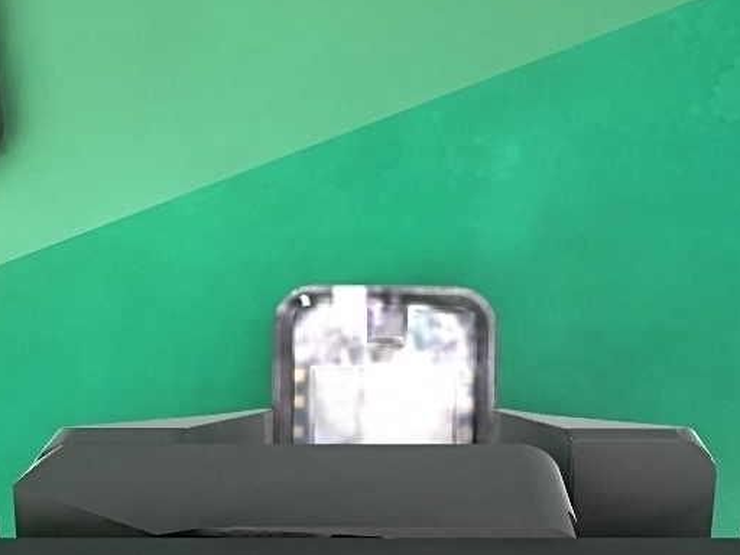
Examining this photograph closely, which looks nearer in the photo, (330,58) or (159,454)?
(159,454)

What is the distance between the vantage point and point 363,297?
0.211 meters

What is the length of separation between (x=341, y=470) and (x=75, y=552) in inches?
1.36

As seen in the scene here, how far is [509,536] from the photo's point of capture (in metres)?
0.112

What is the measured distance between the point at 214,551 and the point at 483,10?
19.2 centimetres

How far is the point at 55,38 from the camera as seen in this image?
0.882ft

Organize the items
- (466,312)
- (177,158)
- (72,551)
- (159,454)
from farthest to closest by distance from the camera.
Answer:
(177,158) > (466,312) > (159,454) > (72,551)

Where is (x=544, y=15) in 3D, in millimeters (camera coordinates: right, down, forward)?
(47, -70, 266)

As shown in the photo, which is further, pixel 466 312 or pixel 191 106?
pixel 191 106

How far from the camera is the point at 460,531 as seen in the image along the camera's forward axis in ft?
0.369

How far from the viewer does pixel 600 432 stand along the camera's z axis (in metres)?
0.136

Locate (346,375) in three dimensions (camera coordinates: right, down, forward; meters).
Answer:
(-0.005, 0.020, 0.209)

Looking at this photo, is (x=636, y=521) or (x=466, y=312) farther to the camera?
(x=466, y=312)

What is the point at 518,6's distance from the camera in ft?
0.874

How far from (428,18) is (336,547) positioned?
0.186m

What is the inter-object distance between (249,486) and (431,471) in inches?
0.92

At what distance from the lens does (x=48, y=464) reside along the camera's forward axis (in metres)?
0.130

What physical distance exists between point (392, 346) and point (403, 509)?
9.2 centimetres

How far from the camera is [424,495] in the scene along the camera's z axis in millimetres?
123

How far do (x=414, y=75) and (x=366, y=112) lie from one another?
0.053 ft

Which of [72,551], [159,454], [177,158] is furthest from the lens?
[177,158]

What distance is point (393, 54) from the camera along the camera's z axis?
0.266 metres

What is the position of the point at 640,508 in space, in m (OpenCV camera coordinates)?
(0.037, 0.032, 0.136)
